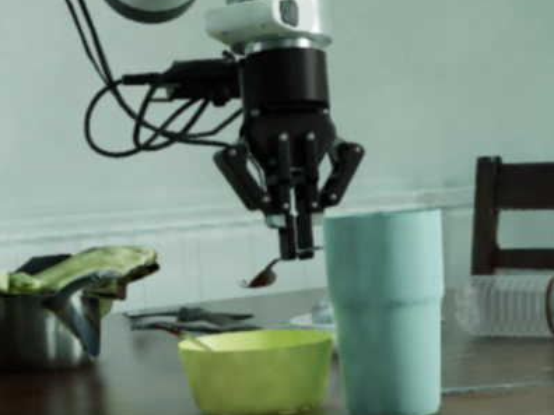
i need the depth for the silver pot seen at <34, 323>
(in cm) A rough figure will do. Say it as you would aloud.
one hundred nineteen centimetres
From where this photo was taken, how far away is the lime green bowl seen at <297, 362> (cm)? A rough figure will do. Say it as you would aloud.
eighty-nine centimetres
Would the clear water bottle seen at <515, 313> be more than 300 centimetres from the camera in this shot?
no
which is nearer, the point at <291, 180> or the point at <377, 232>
the point at <377, 232>
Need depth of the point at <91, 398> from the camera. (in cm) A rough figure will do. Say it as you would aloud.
one hundred three centimetres
